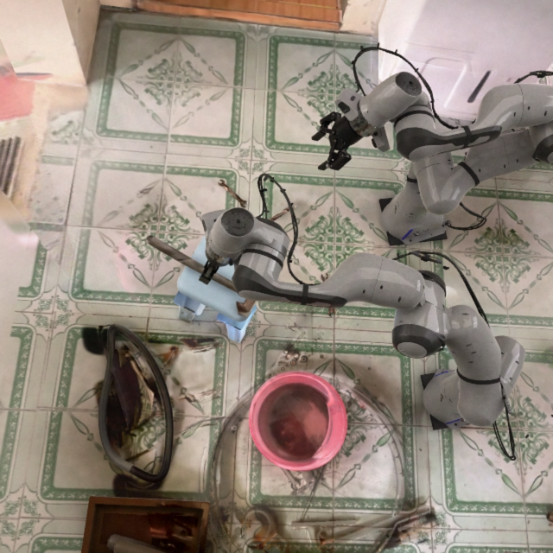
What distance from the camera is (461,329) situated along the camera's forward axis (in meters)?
1.427

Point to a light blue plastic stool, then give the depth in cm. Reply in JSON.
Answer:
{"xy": [206, 294], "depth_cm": 179.4}

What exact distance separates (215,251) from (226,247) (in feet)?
0.208

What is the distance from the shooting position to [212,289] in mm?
1801

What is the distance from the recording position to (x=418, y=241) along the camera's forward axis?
210.8cm

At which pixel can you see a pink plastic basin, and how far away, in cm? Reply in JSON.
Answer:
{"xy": [290, 407], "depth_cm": 186.3}

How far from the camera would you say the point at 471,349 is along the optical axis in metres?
1.453

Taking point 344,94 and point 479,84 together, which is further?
point 479,84

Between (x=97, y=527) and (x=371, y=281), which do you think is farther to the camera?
(x=97, y=527)

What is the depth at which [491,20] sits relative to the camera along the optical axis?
5.716ft

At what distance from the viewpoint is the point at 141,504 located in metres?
1.684

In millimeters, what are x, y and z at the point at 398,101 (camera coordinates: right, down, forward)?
(287, -411, 1475)

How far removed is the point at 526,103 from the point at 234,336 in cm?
102.2

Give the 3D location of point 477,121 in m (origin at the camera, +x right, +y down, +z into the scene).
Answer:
(0.490, -0.378, 1.533)

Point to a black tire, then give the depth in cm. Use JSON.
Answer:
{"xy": [167, 464], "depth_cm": 176.0}

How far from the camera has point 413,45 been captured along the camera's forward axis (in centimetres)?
185.7

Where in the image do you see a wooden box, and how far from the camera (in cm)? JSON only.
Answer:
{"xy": [172, 525], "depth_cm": 170.1}

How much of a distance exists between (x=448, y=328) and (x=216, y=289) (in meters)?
0.678

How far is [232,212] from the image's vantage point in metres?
1.369

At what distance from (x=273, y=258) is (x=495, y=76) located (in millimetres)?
1066

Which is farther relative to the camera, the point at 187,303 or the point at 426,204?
the point at 187,303
